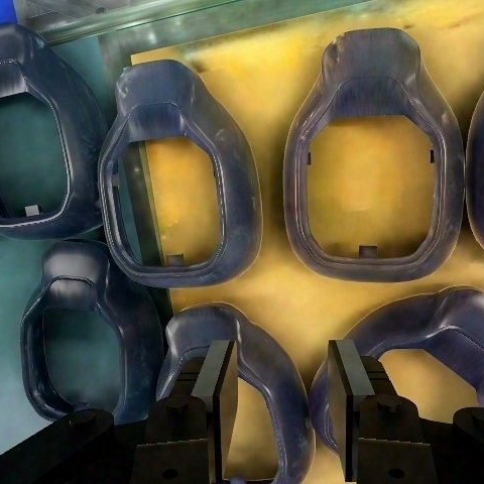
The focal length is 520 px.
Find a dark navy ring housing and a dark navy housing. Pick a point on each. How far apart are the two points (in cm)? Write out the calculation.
Dark navy ring housing: pixel (391, 61), depth ≈ 23.7 cm
Dark navy housing: pixel (81, 131), depth ≈ 28.5 cm
Offset in the image plane ≈ 15.9 cm
Depth offset = 28.5 − 23.7 = 4.8 cm
Total distance = √(offset in the image plane² + depth offset²) = √(15.9² + 4.8²) = 16.6 cm
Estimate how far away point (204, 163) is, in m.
0.29
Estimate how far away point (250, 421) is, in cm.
31.8
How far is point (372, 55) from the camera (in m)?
0.24
